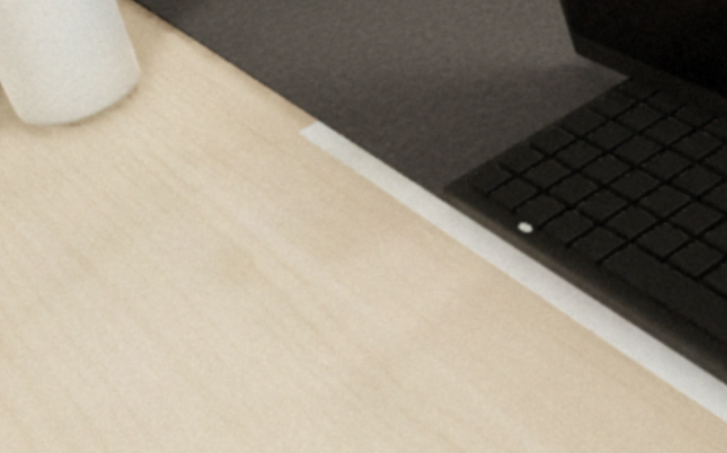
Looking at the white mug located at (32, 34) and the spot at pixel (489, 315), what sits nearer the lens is the spot at pixel (489, 315).
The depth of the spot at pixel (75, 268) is 67.6 centimeters.
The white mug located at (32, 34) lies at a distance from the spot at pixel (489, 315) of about 33.6 centimeters.
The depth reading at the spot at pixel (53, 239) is 70.3 centimeters.
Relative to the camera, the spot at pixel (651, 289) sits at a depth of 52.6 centimeters.
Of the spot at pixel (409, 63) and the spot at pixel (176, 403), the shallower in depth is the spot at pixel (176, 403).
